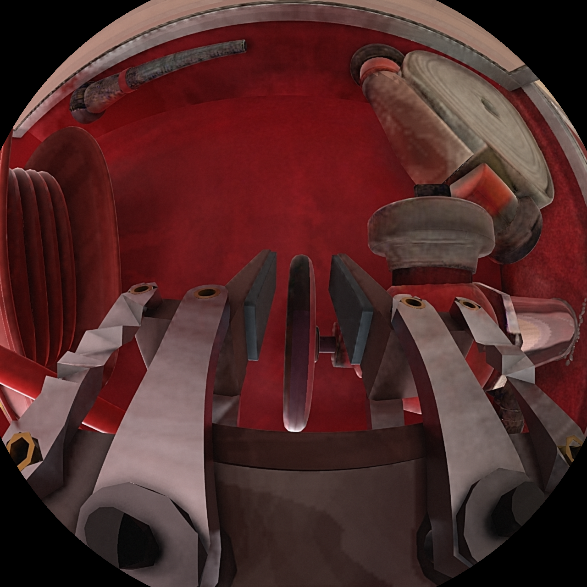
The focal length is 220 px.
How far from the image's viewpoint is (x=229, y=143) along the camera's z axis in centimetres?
29.3

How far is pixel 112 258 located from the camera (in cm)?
17.2

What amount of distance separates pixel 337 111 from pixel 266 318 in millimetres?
407

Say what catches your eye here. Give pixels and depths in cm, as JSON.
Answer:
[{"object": "grey fire nozzle", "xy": [196, 59], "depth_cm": 17.1}, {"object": "rolled fire hose", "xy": [445, 96], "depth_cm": 13.1}]

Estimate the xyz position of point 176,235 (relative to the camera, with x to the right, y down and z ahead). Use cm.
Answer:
(-16.3, -8.1, 27.7)

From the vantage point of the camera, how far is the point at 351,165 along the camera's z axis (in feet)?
0.945

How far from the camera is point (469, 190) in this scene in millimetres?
159

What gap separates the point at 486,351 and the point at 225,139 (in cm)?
39.9

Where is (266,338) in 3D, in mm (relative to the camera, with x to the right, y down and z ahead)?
(-33, 53, 264)

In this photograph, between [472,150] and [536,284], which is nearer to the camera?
[472,150]

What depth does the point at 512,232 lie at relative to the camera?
15.3 centimetres

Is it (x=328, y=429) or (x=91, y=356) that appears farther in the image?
(x=328, y=429)

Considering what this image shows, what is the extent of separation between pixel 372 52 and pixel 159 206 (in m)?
0.405

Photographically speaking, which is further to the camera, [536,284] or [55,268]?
[536,284]

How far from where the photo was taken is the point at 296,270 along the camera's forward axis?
0.380 feet

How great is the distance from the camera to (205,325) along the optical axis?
34mm

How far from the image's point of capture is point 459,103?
13.2 centimetres

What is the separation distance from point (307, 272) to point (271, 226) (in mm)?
183
